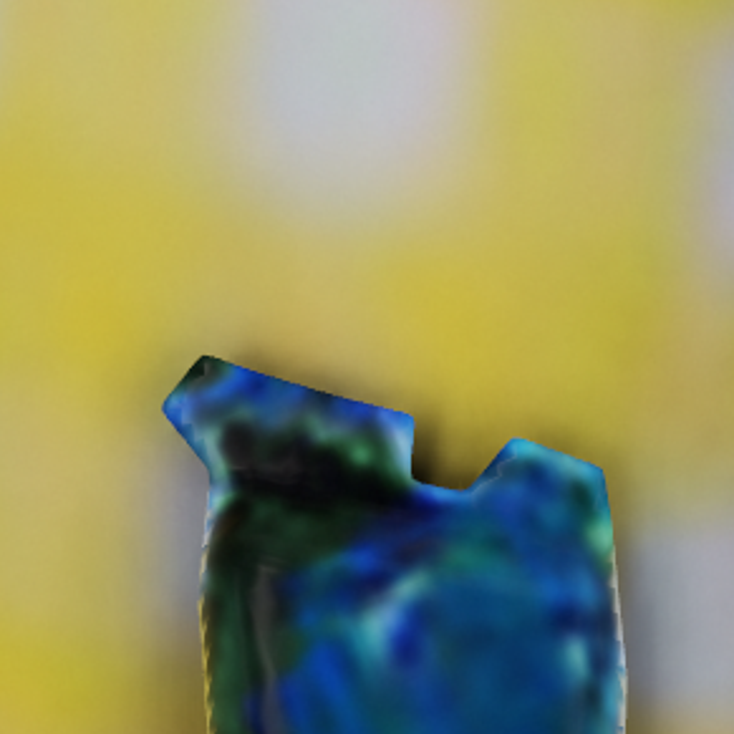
Where along the depth axis is the surface at (61, 525), counting from the camera? No need to be exact.
7 inches

What is the distance between the camera and the blue small packet seen at (384, 722)? No need to be exact.
6 inches

So how far away from us is the surface at (182, 160) in this picture? No need to be exact.
7 inches

what depth is the surface at (240, 160) at
No need to be exact.
7 inches

What is the true 3D distance from the blue small packet seen at (384, 722) to the surface at (329, 225)? No need to be exact.
2 inches

Depth reading at the surface at (402, 248)? No need to be exact.
7 inches

Compute the depth of the surface at (329, 225) in camera coordinates. No need to be exact.
7 inches

